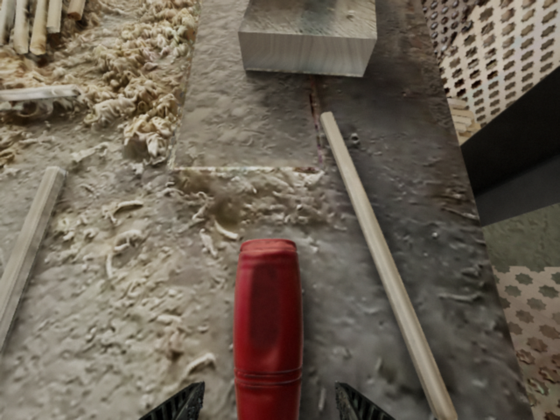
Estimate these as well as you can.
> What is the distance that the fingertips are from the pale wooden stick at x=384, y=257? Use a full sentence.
From the fingertips, the distance to the pale wooden stick at x=384, y=257 comes to 8.9 centimetres.
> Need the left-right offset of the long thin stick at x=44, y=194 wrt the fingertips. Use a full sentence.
Centering the tool tip on the long thin stick at x=44, y=194 calls for a sideways translation of 16.4 centimetres to the left.
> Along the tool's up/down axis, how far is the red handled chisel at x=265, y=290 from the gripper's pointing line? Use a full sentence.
On the wrist cam picture, the red handled chisel is away from where the fingers aim, vertically, by 3.9 centimetres up.
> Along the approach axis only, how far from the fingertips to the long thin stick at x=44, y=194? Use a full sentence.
Along where the gripper points, the separation between its tips and the long thin stick at x=44, y=194 is 5.6 centimetres.
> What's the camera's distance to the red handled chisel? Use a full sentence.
From the look of it, the red handled chisel is 10.0 centimetres from the camera.
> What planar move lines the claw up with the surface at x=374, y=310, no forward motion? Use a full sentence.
To point right at the surface at x=374, y=310, I need to shift 6.1 centimetres to the right and 1.6 centimetres up.
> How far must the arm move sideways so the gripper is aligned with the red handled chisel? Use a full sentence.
Centering the tool tip on the red handled chisel calls for a sideways translation of 0.3 centimetres to the left.
